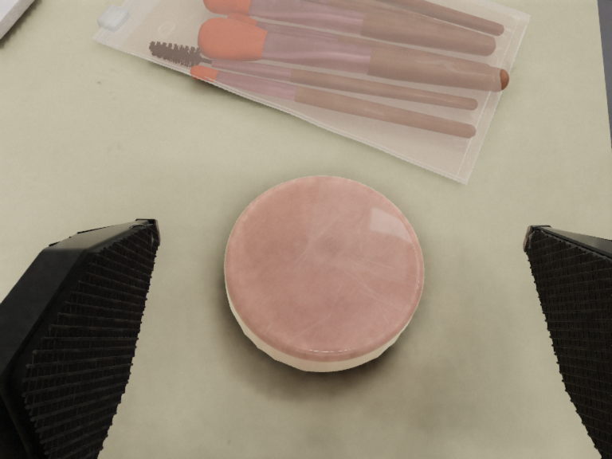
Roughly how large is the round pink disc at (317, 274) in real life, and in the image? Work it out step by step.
Actual size ≈ 5.3 cm
Edges: (225, 281), (423, 266)
Size in the image = sqrt((423 - 225)^2 + (281 - 266)^2) = 199 px
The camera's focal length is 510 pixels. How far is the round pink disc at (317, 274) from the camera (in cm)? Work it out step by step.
Distance = focal length * actual size / size in the image = 510 * 5.3 / 199 = 13.6 cm
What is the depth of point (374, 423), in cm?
13.6
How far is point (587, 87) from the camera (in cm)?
19.1
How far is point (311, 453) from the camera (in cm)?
13.2
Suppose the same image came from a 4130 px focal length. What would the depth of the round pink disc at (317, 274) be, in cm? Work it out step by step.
Distance = focal length * actual size / size in the image = 4130 * 5.3 / 199 = 110.0 cm
